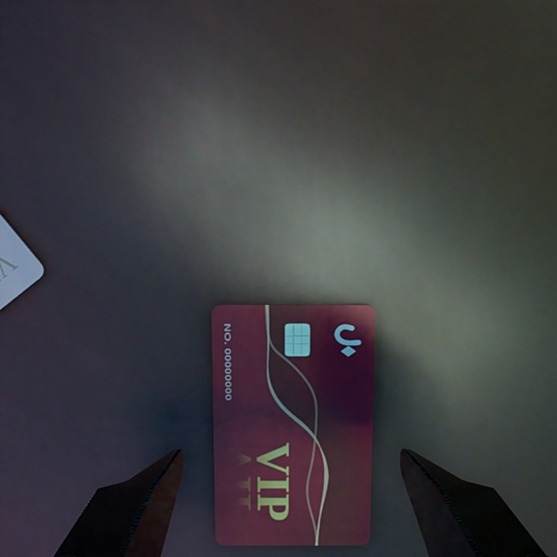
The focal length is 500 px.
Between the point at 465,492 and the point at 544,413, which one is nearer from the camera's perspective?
the point at 465,492

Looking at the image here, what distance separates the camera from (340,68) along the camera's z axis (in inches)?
6.20

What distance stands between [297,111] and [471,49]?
2.26 inches

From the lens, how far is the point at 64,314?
0.167 meters

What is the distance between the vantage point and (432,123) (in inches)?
6.28

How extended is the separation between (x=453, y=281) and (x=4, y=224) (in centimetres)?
14.8

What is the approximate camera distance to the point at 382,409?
6.75 inches

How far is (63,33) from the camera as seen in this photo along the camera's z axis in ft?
0.512

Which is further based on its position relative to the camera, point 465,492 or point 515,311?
point 515,311

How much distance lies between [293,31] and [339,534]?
16.8 cm

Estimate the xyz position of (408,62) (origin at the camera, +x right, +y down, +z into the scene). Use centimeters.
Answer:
(4.1, -6.8, 15.7)

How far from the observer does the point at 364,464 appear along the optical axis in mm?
172

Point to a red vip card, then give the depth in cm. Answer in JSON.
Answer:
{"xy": [285, 381], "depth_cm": 16.8}

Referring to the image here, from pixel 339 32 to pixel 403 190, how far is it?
2.09 inches

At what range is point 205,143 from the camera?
160 millimetres

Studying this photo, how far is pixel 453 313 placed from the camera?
0.167 metres

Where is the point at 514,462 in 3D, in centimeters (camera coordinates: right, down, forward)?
(8.2, 6.4, 17.4)
